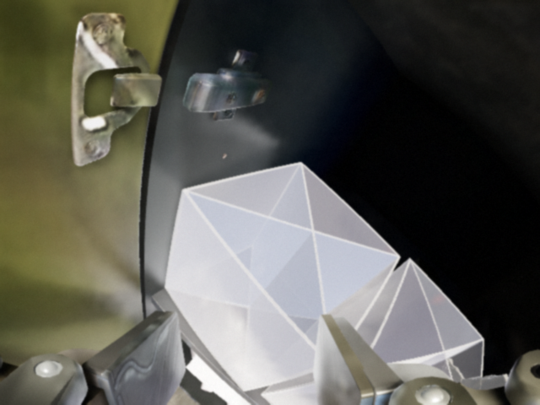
[request] Where along the depth axis is the translucent faceted container located at (236, 235), counting from the camera? In cm, please. Leave out the unit.
[reply] 19.6
[request] What is the direct line distance between the translucent faceted container located at (236, 235) and the spot at pixel (221, 40)? In cm, please. Leave out the unit.
[reply] 14.3
[request] Would the spot at pixel (148, 353) be more than 3 centimeters from the camera in this shot?
[reply] yes
[request] The spot at pixel (386, 237) is how far from the spot at pixel (294, 160)? In cm, please. Leave out the unit.
[reply] 36.9
[request] Let me know how far beyond the spot at pixel (294, 160) the spot at pixel (386, 237) sits along the viewing direction. In cm, please. Leave out the unit.
[reply] 23.2
[request] How much farther into the scene does the spot at pixel (466, 55) lie than the spot at pixel (19, 308)? In cm, please. Leave out the unit.
[reply] 2.1
[request] Quick one: depth of the spot at pixel (221, 40)? In cm, please. Leave out the unit.
[reply] 10.2
